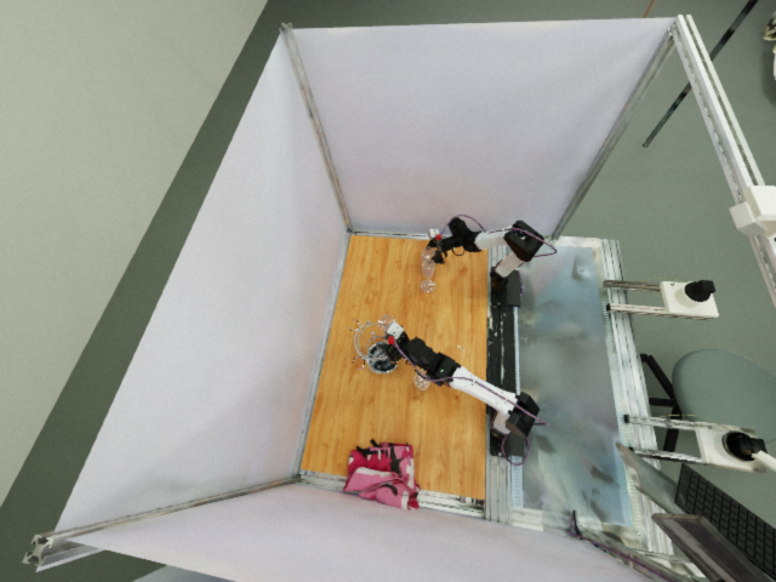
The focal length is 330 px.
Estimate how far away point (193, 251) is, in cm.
66.7
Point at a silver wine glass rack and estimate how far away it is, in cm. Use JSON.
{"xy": [374, 364], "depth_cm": 141.6}
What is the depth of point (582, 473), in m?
1.198
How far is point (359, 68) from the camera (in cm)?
101.7
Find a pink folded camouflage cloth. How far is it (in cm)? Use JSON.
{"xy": [384, 478], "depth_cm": 117.1}
